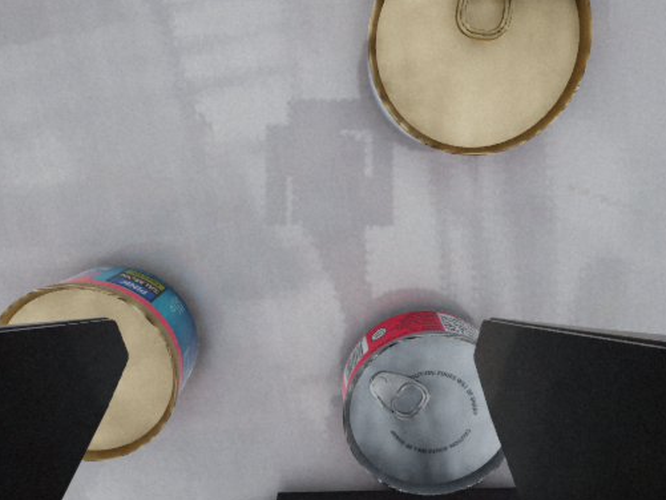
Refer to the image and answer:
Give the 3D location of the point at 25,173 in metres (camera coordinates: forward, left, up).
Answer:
(0.240, 0.152, 0.038)

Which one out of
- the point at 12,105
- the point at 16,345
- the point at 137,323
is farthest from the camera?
the point at 12,105

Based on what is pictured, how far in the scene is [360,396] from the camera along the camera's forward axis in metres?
0.23

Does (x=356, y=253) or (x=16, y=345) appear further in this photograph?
(x=356, y=253)

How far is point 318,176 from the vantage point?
23.9 cm

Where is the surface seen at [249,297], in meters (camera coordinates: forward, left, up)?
(0.253, 0.044, -0.025)

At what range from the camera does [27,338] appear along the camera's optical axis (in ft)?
0.23

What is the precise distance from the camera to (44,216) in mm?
245

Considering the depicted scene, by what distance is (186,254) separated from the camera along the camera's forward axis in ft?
0.81

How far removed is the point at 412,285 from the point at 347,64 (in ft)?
0.37

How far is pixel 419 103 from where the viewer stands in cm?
19.1

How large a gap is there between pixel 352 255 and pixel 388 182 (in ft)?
0.14

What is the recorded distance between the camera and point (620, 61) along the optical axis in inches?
8.94

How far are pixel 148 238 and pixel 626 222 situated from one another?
0.794ft

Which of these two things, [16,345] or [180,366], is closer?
[16,345]

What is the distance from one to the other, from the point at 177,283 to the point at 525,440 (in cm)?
20.8

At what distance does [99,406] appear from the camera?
3.55 inches
